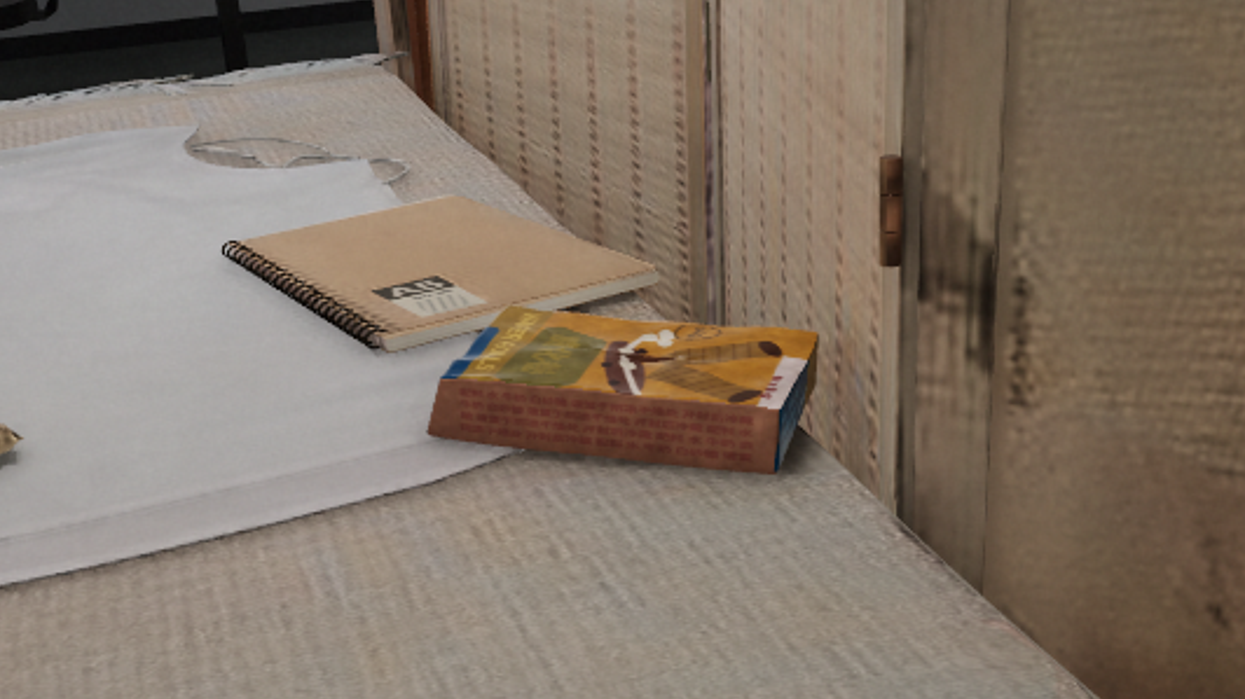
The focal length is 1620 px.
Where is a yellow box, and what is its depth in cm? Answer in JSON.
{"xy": [516, 370], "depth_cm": 66.2}
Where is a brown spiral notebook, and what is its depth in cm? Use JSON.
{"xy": [450, 251], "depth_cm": 88.3}
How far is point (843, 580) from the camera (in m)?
0.550
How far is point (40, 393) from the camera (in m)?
0.738
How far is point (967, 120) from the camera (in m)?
0.550
